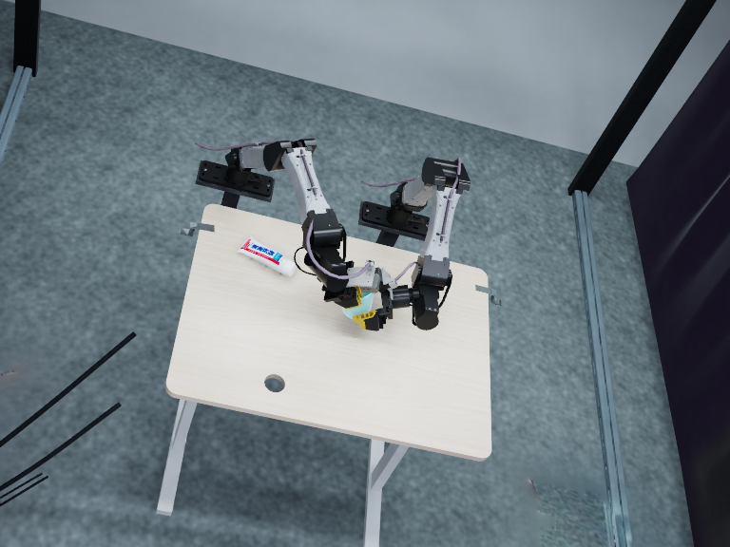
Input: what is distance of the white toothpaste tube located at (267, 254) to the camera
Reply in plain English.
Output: The camera depth at the white toothpaste tube located at (267, 254) is 8.7 feet.
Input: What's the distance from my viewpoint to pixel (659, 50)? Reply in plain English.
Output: The range from the camera to pixel (659, 50) is 12.4 feet.
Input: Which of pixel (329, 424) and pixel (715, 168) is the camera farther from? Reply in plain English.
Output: Between pixel (715, 168) and pixel (329, 424), the one that lies farther from the camera is pixel (715, 168).
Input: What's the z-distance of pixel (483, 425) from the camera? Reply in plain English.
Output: From the viewpoint of this photo, pixel (483, 425) is 8.4 feet away.
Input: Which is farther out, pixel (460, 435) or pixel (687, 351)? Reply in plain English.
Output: Of the two, pixel (460, 435) and pixel (687, 351), the farther is pixel (687, 351).
